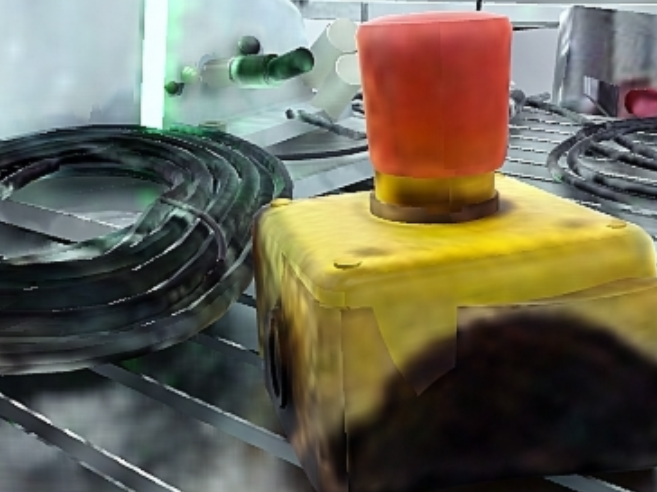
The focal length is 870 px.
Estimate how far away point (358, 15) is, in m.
0.870
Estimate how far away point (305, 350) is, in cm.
17.9
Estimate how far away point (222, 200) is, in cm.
27.7
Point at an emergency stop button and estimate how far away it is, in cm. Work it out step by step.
Location: (529, 341)
Edges: (417, 12), (486, 482)
Apparent size = √((486 - 417)² + (482 - 12)²) = 475 px
Physical size ≈ 10.0 cm
Depth = focal length × physical size / apparent size = 870 × 10.0 / 475 = 18.3 cm
